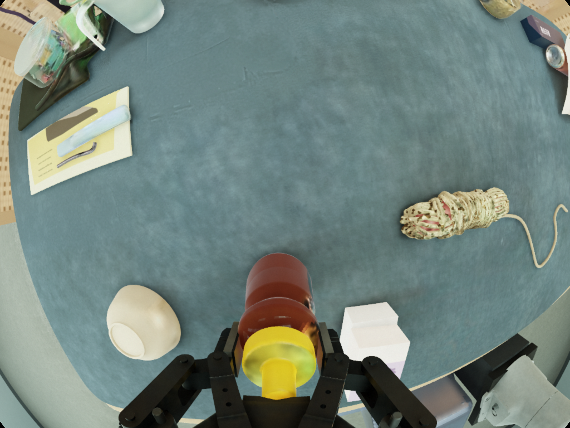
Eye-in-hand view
Q1. At what distance from the camera does the pale round container @ (136, 332) appear? Measure in millimeters.
A1. Maybe 227mm.

Q2. From this vantage point, how far off is the light blue bar @ (99, 123)? Measure in millimeters.
A2. It's roughly 233mm from the lens.

Q3. Could you check if the spot at pixel (165, 158) is closer to the camera than 490mm?
A3. yep

Q4. How far does the camera sit from the spot at pixel (333, 38)? Measure in millimeters.
A4. It's about 237mm away.

Q5. Estimate the distance between the camera and the spot at pixel (48, 157). Measure in millimeters.
A5. Roughly 246mm.

